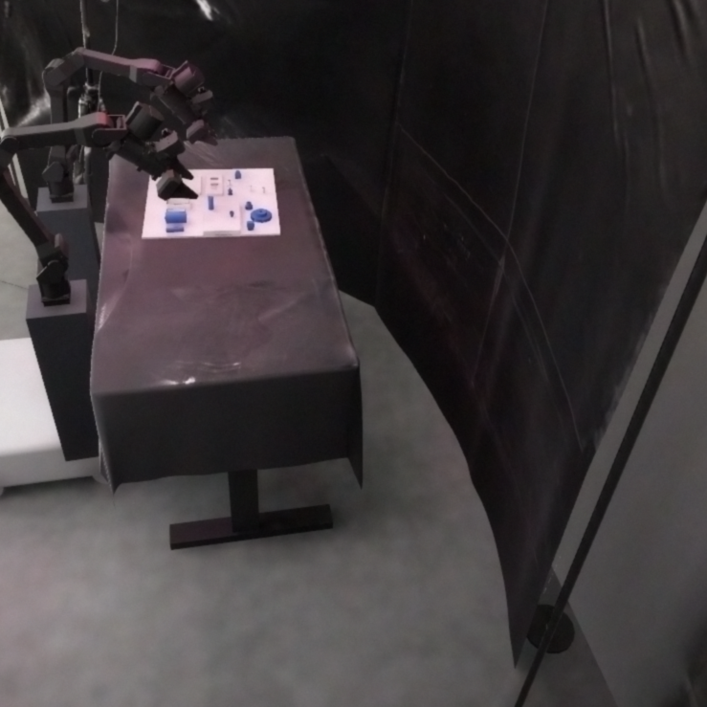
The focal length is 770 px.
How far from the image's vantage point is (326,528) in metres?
2.35

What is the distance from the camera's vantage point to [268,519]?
2.33m

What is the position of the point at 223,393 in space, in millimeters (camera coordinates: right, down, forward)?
(-296, 91, 1757)

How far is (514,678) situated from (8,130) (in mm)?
1800

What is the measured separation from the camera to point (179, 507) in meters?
2.38

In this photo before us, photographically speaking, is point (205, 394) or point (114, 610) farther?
point (114, 610)

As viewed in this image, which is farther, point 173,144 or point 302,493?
point 302,493

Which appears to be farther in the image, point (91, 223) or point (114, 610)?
point (91, 223)

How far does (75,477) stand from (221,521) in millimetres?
472

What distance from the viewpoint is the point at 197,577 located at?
7.236ft

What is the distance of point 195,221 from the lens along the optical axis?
2.21 m

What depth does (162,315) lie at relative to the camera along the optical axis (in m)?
1.90

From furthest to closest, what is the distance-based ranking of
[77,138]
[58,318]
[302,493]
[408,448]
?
[408,448], [302,493], [58,318], [77,138]

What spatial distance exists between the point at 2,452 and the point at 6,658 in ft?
1.83

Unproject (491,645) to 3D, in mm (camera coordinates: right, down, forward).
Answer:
(371, 786, 2100)

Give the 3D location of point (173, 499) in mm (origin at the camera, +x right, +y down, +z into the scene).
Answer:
(-557, 452, 2401)

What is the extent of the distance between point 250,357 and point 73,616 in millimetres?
915

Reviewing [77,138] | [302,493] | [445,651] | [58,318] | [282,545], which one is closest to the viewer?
[77,138]

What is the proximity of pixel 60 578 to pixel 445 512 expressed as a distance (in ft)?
3.74

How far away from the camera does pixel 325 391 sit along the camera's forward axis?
1819 mm

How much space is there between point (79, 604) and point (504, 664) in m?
1.16

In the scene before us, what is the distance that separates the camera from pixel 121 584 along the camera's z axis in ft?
7.14

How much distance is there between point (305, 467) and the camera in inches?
99.46
